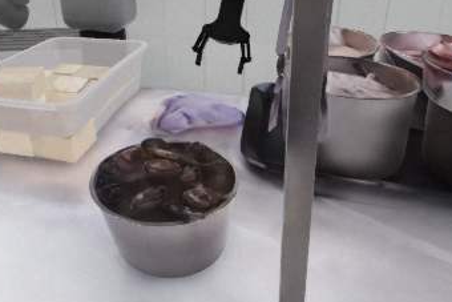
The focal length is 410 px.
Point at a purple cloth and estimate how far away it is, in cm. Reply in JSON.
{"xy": [164, 119], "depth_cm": 80.2}
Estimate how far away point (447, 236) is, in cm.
51.4
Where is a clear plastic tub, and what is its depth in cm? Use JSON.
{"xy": [101, 104], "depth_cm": 74.8}
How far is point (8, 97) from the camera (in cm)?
65.2
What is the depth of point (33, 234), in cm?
52.1
